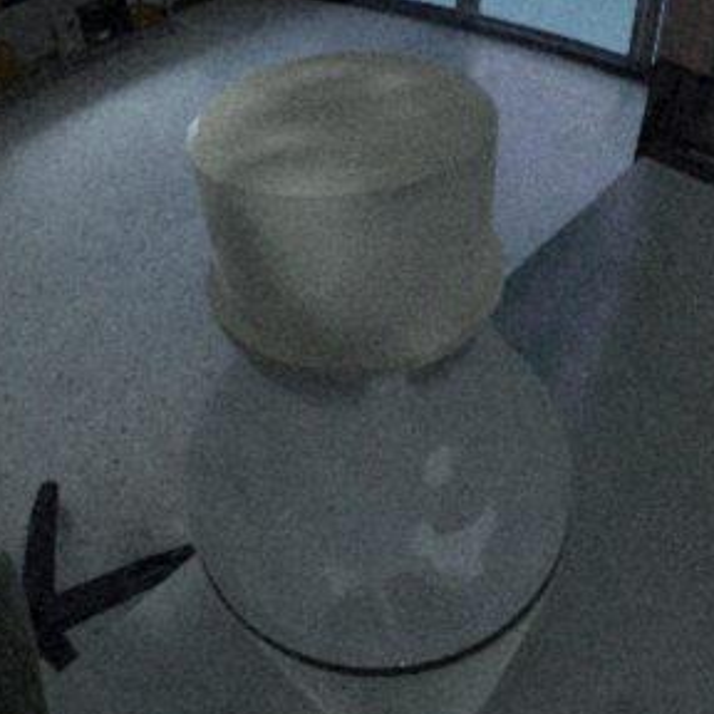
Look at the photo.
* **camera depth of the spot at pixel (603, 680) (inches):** 7.3
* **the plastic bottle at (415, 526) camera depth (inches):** 2.7
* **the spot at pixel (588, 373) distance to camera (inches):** 11.0
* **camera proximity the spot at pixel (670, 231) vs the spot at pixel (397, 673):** spot at pixel (397, 673)
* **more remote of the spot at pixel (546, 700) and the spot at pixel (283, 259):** spot at pixel (546, 700)
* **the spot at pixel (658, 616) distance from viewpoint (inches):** 7.8
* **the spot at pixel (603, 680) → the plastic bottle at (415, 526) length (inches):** 6.8
